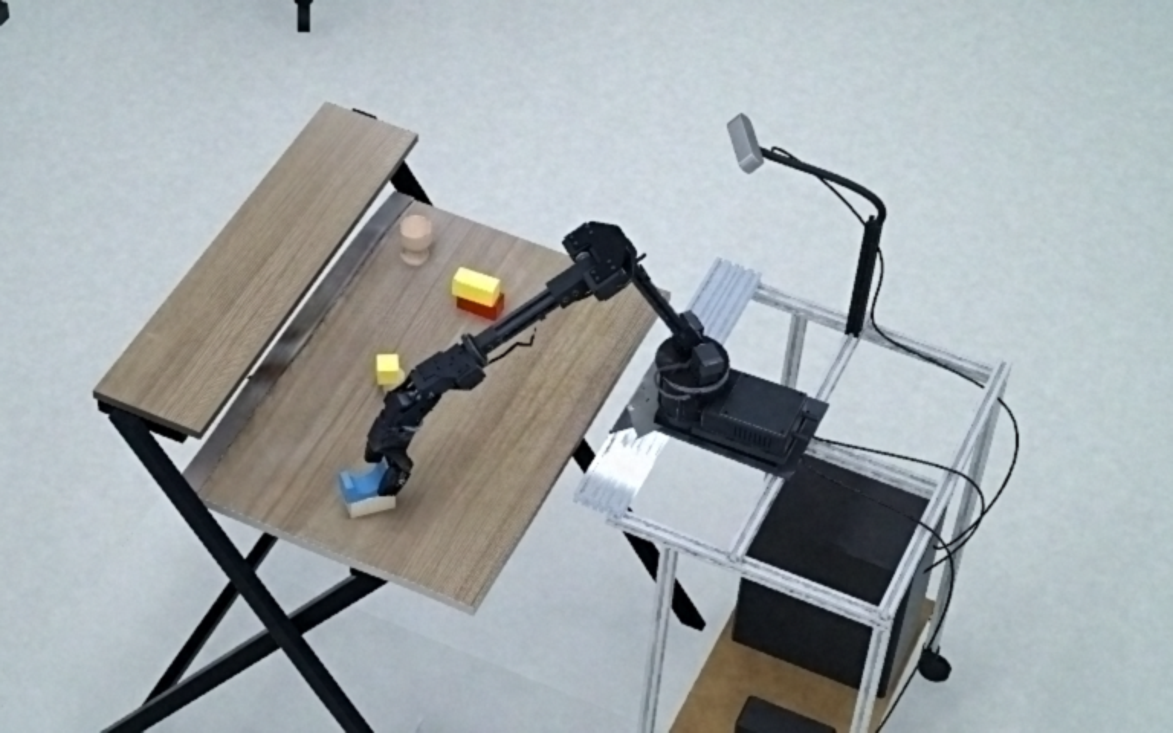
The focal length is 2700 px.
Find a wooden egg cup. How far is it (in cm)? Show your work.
Pixel: (410, 229)
Edges: (415, 215), (415, 265)
Size in pixels = 265 - 215 = 50 px
Actual size ≈ 7.1 cm
Depth = focal length * actual size / size in pixels = 2700 * 7.1 / 50 = 383.4 cm
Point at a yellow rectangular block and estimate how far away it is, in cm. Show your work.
Pixel: (471, 290)
Edges: (453, 279), (499, 294)
Size in pixels = sqrt((499 - 453)^2 + (294 - 279)^2) = 48 px
Actual size ≈ 6.7 cm
Depth = focal length * actual size / size in pixels = 2700 * 6.7 / 48 = 376.9 cm
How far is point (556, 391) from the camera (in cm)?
369.3
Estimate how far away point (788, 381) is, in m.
3.976
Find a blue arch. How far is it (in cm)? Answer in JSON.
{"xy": [358, 487], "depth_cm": 349.5}
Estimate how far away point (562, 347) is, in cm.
375.1
